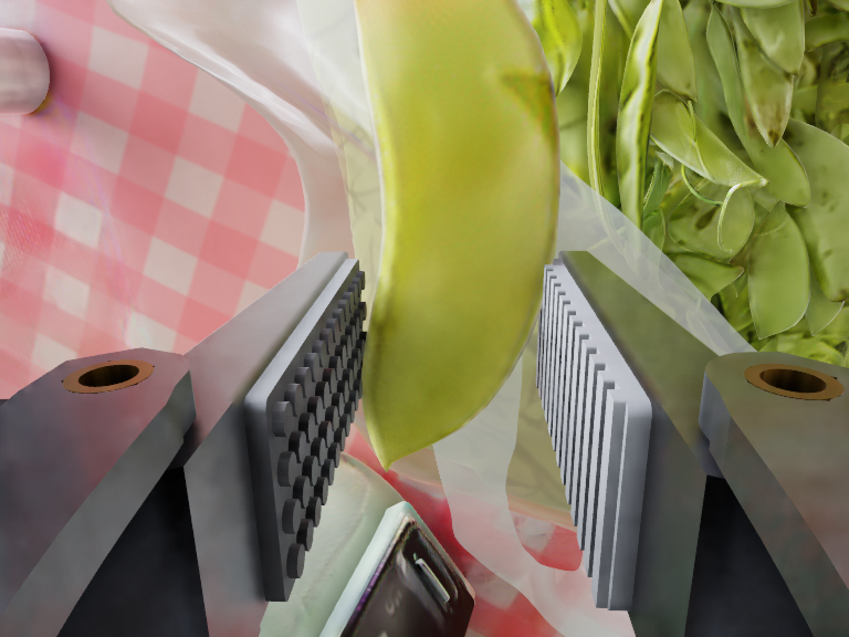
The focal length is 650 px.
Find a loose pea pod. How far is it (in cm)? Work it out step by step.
Pixel: (436, 160)
Opposite edges: (381, 236), (557, 232)
Size in pixels = sqrt((557 - 381)**2 + (236 - 232)**2) = 176 px
Physical size ~ 2.7 cm
Distance from the camera = focal length * physical size / size in pixels = 650 * 2.7 / 176 = 10.0 cm
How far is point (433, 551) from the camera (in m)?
0.390
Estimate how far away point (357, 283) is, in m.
0.099
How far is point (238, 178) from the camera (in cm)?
41.8
